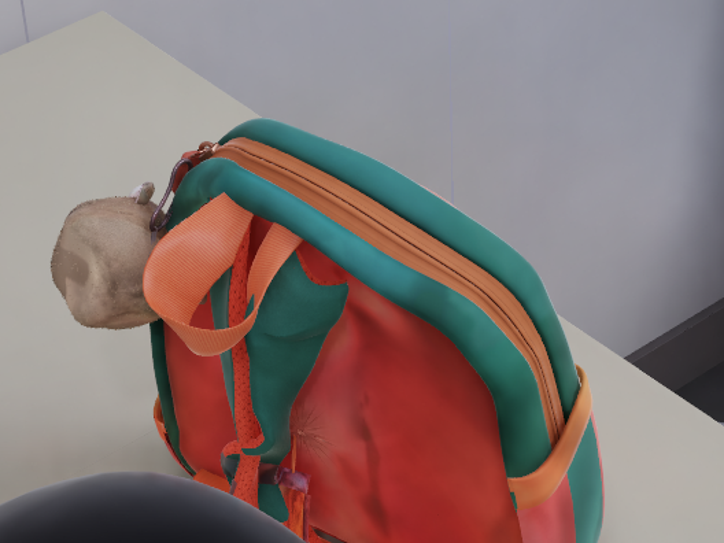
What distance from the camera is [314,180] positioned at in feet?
3.34

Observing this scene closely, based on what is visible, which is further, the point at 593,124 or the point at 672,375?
the point at 672,375

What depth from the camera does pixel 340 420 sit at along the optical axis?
1.07 meters

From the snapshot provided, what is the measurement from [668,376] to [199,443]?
1.29 m

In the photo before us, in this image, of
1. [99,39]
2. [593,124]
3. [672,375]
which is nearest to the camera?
[99,39]

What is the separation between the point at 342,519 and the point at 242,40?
2.257 feet

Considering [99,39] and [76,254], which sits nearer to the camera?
[76,254]

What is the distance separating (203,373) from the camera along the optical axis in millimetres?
1119

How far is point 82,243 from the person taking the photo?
1.08m

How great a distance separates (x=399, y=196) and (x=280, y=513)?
18.9 centimetres

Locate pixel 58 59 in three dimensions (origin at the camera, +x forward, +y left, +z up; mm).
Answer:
(1581, 216, 151)

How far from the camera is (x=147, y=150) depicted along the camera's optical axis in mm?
1487

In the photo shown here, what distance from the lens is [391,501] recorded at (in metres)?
1.09

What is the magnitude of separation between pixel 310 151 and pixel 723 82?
4.069ft

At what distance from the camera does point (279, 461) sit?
1096mm

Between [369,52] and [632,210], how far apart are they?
458mm

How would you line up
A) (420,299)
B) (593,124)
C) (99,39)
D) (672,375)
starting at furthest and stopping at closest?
(672,375) → (593,124) → (99,39) → (420,299)

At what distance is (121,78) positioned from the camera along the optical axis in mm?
1557

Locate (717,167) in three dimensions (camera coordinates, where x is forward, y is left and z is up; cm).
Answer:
(226.7, -36.3, 10.6)

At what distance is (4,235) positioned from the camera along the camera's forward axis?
141.7 centimetres

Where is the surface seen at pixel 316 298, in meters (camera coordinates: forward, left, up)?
(1.005, 0.021, -0.012)

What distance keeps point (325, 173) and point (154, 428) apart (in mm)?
296

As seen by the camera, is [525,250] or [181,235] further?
[525,250]
